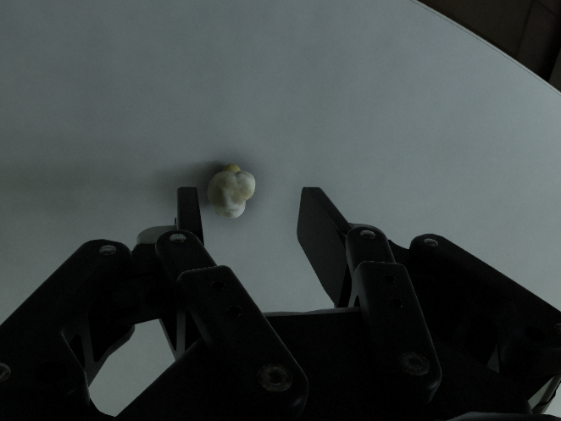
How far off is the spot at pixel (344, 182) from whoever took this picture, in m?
0.212 metres

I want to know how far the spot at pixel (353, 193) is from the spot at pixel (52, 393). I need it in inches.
6.7 inches

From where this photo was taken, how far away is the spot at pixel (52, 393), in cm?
6.5 centimetres

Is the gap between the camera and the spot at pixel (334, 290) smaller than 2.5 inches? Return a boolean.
false

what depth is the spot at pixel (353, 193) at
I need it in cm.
21.6 centimetres

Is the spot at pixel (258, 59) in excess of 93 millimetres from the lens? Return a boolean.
true

